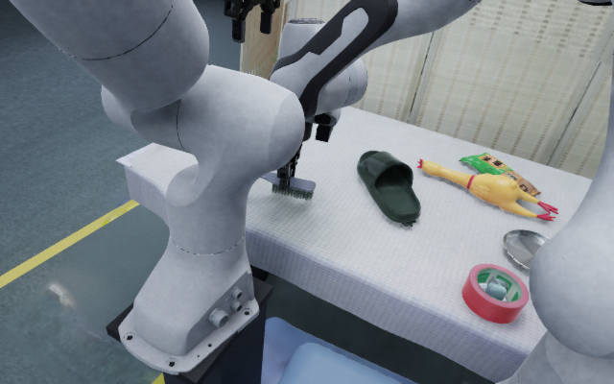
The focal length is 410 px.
If I'm looking through this camera, how far away is the red tape roll near (507, 314)? I need it in millimetres. Reply in plain English. 707 millimeters.
If I'm looking through this camera, how far away is the yellow rubber chicken near (484, 187)? I need it in millimetres. Reply in plain English. 998 millimeters.
If I'm looking through this camera, how far away is the grey brush near (308, 187)? I need it in millimetres. Reply in plain English. 893 millimeters.
